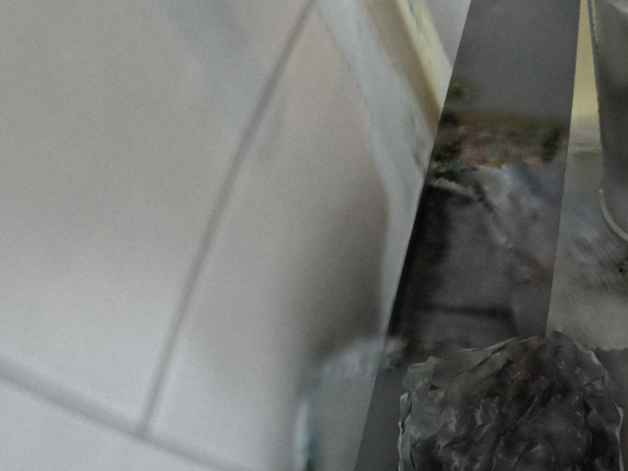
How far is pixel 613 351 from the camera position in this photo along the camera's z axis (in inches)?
6.78

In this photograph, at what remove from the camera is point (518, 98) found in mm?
244

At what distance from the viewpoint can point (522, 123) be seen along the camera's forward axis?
0.775 feet

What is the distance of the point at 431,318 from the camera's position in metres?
0.208

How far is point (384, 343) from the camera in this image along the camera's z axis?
211 mm

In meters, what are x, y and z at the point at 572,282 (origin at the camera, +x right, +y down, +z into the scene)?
(0.084, 0.014, 0.190)

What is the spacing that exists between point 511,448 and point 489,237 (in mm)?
90

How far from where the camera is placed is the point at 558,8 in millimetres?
265

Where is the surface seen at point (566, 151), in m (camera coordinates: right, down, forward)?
(0.094, -0.034, 0.221)

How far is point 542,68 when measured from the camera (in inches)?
9.77

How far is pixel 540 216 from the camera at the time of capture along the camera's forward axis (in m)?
0.211

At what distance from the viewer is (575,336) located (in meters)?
0.180

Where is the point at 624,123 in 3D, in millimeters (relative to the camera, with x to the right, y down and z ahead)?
(79, -31, 145)
